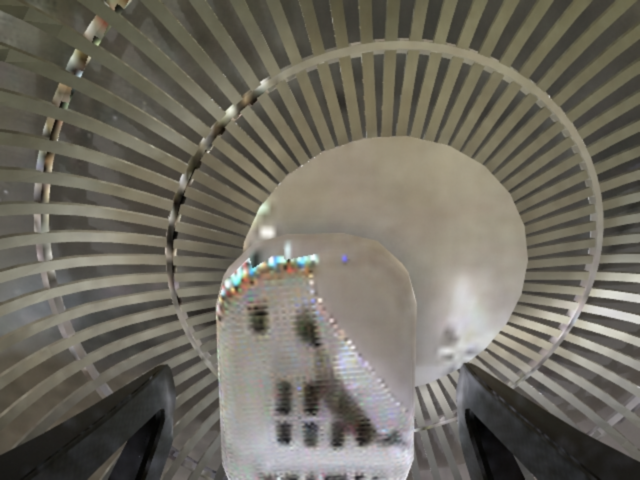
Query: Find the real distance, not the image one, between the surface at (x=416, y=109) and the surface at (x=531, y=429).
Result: It comes to 7.6 cm.
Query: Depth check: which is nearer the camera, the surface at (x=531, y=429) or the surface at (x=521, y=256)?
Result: It looks like the surface at (x=531, y=429) is nearer.
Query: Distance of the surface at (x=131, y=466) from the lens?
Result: About 8.4 cm from the camera.
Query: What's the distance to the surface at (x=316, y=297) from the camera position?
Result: It's 8.4 cm away.
